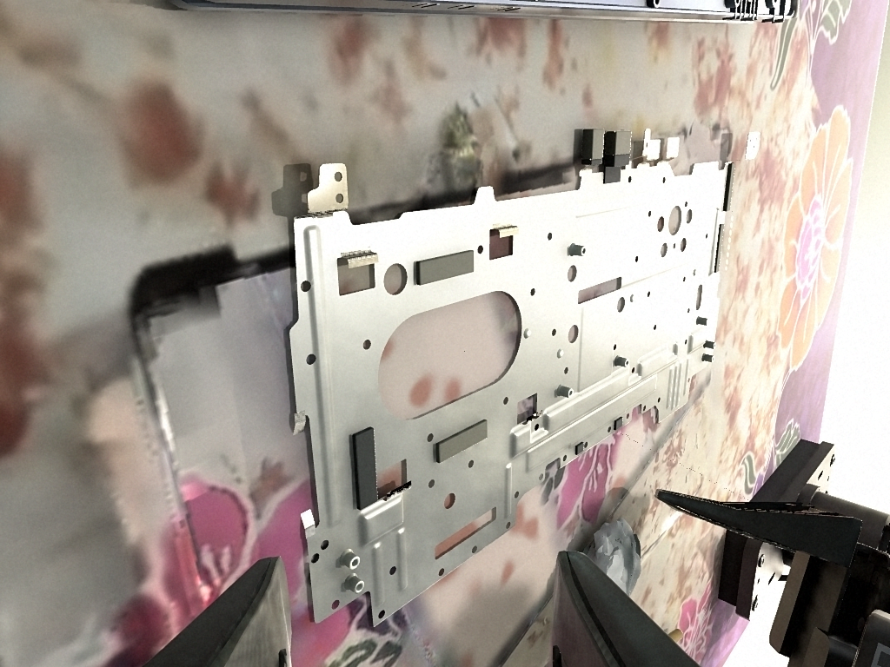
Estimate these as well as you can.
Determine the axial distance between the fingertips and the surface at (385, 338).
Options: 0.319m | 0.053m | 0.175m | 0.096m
0.096m

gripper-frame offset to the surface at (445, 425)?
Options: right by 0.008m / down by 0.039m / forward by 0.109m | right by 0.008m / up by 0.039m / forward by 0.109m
right by 0.008m / down by 0.039m / forward by 0.109m

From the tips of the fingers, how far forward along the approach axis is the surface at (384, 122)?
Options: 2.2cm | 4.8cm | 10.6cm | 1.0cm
10.6cm

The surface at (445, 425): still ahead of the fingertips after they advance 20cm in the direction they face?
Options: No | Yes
No

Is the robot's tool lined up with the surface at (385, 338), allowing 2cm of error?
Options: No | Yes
Yes

